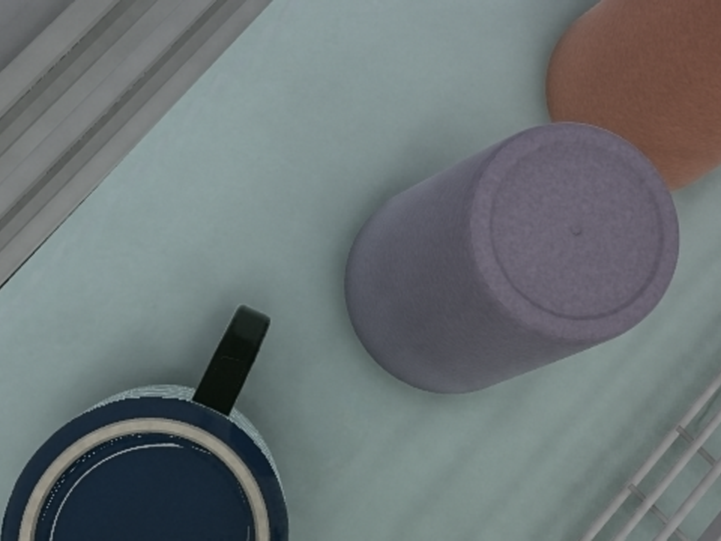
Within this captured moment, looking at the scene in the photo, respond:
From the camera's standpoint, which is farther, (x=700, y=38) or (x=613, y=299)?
(x=700, y=38)

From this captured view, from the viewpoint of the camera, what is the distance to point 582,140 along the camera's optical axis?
24.6 cm

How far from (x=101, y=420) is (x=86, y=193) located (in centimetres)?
13.5

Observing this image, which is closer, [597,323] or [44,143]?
[597,323]

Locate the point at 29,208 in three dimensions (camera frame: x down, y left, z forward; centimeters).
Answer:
(-2.6, 13.6, 36.7)

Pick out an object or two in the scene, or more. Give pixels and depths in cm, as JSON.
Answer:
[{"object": "purple cup", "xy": [508, 224], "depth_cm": 24.1}]

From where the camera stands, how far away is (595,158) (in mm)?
247

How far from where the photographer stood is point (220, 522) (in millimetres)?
258

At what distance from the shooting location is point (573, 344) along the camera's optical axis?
24.2 cm

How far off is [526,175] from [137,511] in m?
0.144

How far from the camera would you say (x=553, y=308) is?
0.239 m

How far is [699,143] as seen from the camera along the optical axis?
0.333 metres

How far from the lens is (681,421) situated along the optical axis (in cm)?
36.0

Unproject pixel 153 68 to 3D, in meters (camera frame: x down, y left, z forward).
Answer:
(-0.086, 0.088, 0.382)

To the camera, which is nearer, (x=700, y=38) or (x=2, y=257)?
(x=700, y=38)

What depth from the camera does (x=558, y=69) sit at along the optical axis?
378 mm

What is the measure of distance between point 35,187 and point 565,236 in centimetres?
22.7
